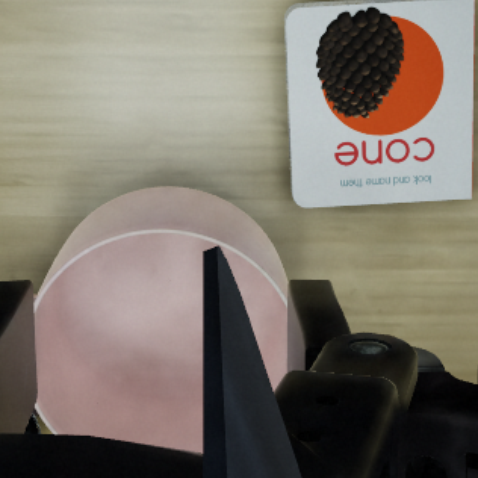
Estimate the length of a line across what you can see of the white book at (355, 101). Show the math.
Physical size ≈ 8.9 cm
Endpoints: (287, 104), (473, 96)
Apparent size = √((473 - 287)² + (104 - 96)²) = 186 px
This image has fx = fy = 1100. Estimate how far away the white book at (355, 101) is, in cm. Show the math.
Depth = focal length · physical size / apparent size = 1100 · 8.9 / 186 = 52.6 cm
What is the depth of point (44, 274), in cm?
57.3
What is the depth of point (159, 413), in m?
0.56
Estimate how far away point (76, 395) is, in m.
0.54
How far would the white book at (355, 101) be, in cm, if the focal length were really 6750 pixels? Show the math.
Depth = focal length · physical size / apparent size = 6750 · 8.9 / 186 = 323.0 cm
